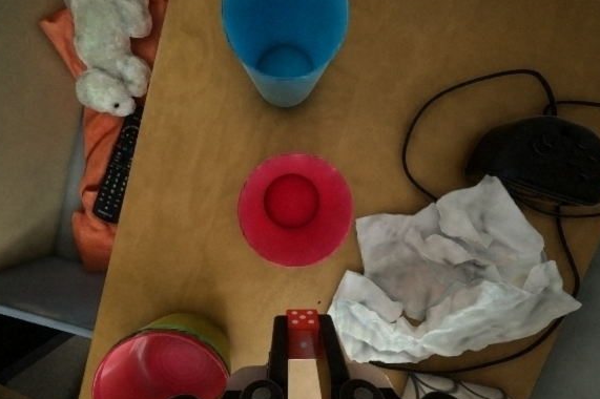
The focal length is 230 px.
TCP lateral offset to the bowl @ (213, 338) (centimeters): left: 8
planar fingertip move to the blue cup @ (274, 42) (centimeters): left: 2, up: 20
the white plush toy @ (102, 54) horizontal side vs hand: left
the bowl @ (213, 338) vertical alignment error from the gripper's centerline, hand camera (centimeters): down: 8
the white crumpled tissues @ (490, 280) forward distance from tips along the gripper's pointing direction (centimeters): 5
end-effector offset to the red cup @ (303, 211) (centimeters): right: 1, up: 4, forward: 13
the white crumpled tissues @ (490, 280) side relative to gripper (left/right): right
